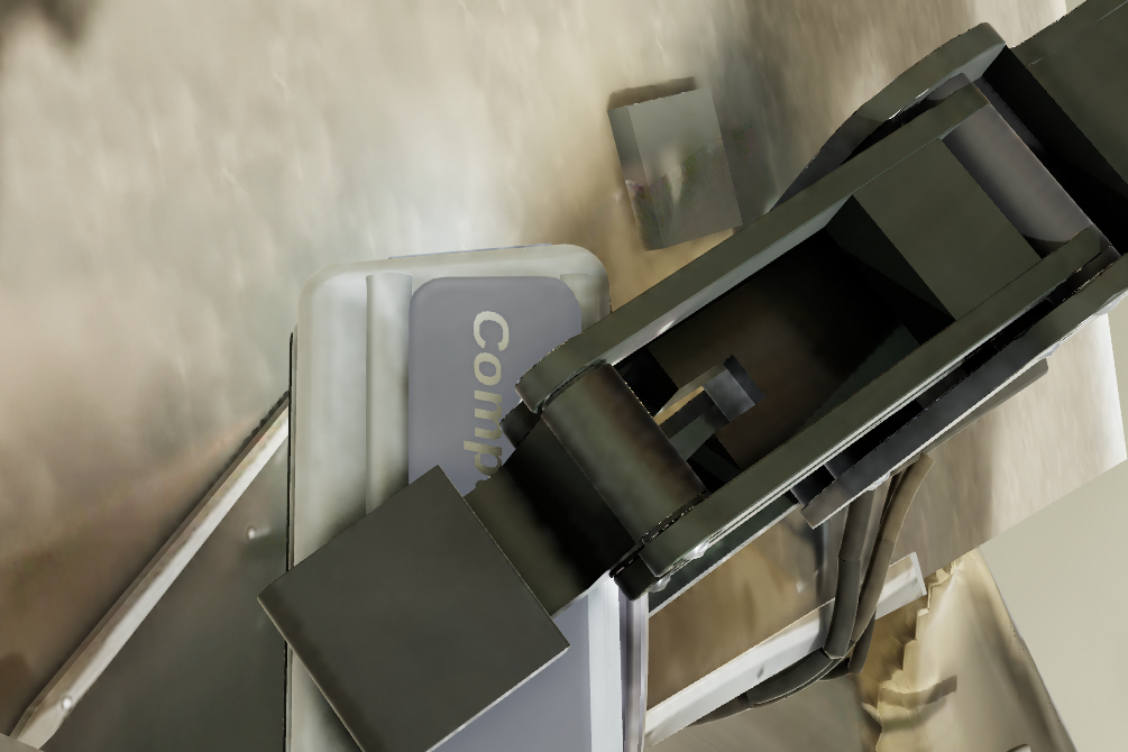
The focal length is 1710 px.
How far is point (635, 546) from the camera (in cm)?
12.8
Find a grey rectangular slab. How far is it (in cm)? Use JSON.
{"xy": [666, 141], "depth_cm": 57.3}
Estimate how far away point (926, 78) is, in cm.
13.9
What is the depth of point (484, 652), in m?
0.133
